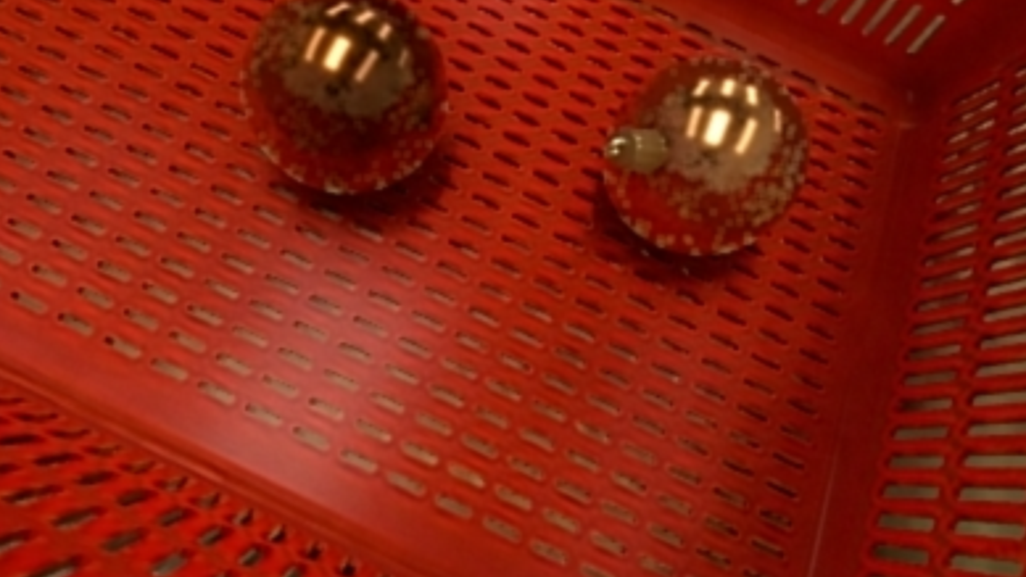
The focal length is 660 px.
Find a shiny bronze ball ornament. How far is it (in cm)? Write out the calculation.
Pixel: (320, 98)
Edges: (240, 86), (447, 86)
Size in the image = 447 - 240 = 207 px
Actual size ≈ 4.5 cm
Depth = focal length × actual size / size in the image = 660 × 4.5 / 207 = 14.3 cm
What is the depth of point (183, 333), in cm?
15.7
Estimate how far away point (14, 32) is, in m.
0.178
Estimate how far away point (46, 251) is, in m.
0.159
